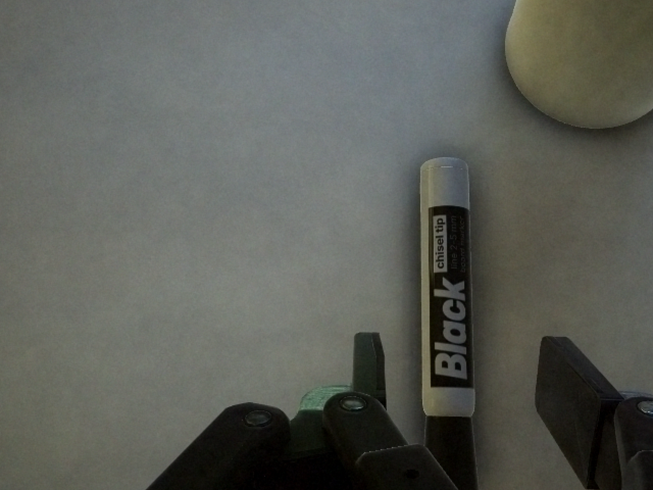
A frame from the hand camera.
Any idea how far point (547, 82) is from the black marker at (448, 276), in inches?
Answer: ~3.2 inches
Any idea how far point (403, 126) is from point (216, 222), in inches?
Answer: ~3.3 inches
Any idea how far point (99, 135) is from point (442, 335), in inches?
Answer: ~6.1 inches
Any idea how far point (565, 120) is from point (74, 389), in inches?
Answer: ~8.3 inches
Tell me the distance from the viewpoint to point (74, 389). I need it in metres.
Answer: About 0.226 metres.
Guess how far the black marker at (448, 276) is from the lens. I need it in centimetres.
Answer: Close to 21.2 centimetres.
